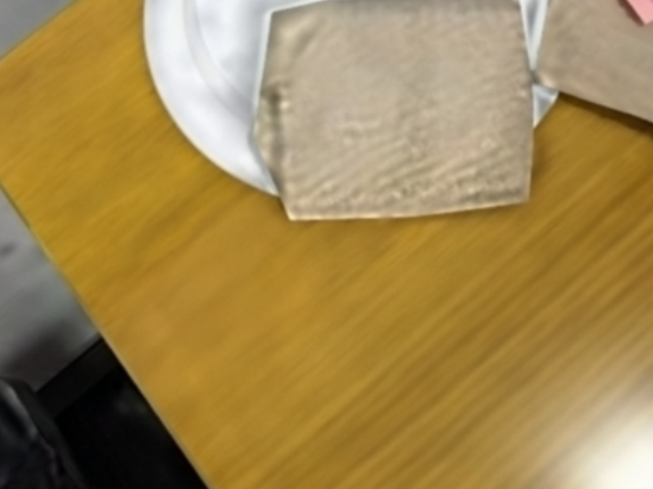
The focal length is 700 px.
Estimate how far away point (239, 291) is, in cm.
27.9
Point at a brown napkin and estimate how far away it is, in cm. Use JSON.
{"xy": [375, 102], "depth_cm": 27.5}
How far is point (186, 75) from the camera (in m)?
0.302
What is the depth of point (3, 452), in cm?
27.1
